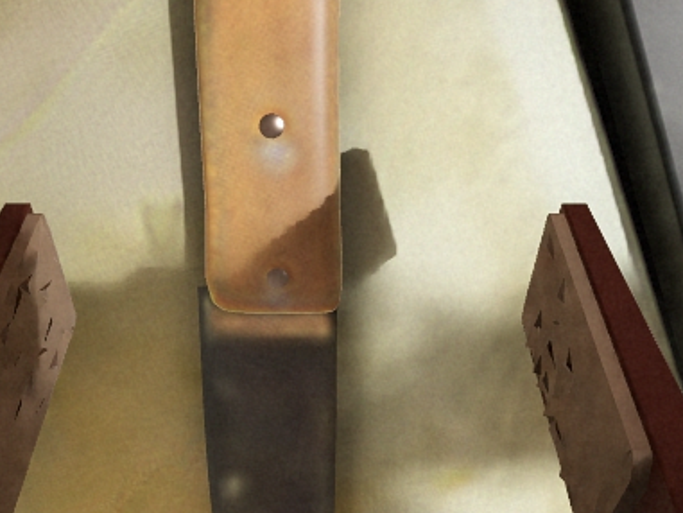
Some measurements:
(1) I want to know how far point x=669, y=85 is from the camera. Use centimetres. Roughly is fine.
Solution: 13 centimetres or so.
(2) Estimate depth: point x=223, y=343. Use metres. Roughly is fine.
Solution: About 0.15 metres.
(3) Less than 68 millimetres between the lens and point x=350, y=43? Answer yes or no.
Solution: No.
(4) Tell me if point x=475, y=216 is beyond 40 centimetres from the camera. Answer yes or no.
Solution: No.
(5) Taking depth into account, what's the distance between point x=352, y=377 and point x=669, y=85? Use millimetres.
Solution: They're about 84 millimetres apart.
